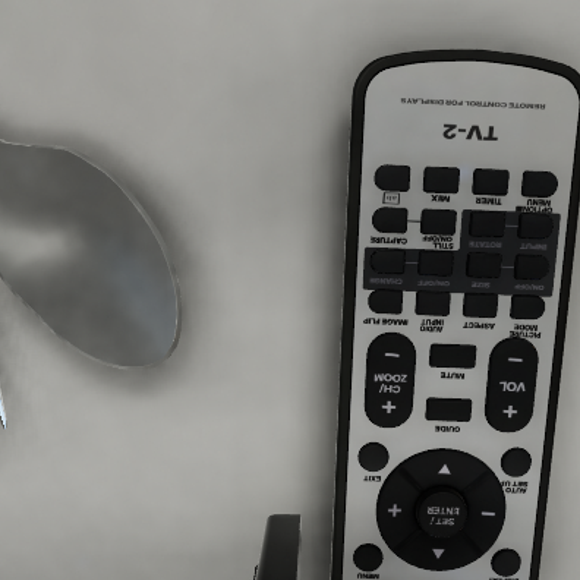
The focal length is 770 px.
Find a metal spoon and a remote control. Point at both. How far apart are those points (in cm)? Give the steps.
Metal spoon: at (93, 295), depth ≈ 18.2 cm
Remote control: at (441, 541), depth ≈ 18.2 cm
Gap across the image ≈ 10.1 cm
Depth gap = 18.2 - 18.2 = 0.0 cm
Straight-line distance = sqrt(gap across the image^2 + depth gap^2) = sqrt(10.1^2 + 0.0^2) = 10.1 cm
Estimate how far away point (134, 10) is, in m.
0.176
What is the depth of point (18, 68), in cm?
17.9
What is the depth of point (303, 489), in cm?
20.3
